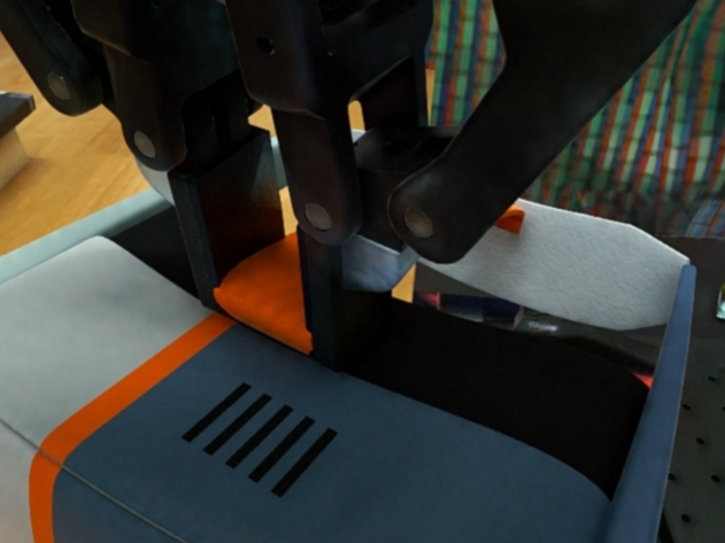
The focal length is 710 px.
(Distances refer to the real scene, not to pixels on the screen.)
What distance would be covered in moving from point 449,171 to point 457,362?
0.071 metres

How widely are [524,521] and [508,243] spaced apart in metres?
0.139

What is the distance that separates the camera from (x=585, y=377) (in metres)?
0.161

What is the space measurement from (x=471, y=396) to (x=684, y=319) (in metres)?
0.076

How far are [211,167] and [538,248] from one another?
143 mm

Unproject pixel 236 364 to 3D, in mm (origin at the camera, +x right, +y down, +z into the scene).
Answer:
(-24, 18, 148)

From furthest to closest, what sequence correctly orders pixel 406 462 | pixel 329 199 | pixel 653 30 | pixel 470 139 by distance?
1. pixel 406 462
2. pixel 329 199
3. pixel 470 139
4. pixel 653 30

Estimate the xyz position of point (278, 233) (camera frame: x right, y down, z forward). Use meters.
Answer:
(-0.018, -0.009, 0.164)

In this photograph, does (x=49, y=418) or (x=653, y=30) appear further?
(x=49, y=418)

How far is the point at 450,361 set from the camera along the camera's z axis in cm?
15.5

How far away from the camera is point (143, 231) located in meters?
0.196

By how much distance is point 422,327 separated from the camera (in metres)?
0.161

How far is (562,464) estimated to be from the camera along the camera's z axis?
140mm

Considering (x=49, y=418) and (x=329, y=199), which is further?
(x=49, y=418)

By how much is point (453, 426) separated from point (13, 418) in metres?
0.079

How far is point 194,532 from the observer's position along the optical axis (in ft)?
0.392

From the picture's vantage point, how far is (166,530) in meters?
0.121

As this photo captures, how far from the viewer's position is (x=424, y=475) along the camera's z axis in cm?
13.0

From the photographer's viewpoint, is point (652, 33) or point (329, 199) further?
point (329, 199)

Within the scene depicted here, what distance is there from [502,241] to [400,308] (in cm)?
10.1

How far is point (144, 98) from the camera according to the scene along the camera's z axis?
12.2 cm

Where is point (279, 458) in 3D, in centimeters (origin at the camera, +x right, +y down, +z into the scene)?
(-1.4, 3.3, 13.0)

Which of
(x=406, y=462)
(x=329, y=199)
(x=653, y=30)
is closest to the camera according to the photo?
(x=653, y=30)
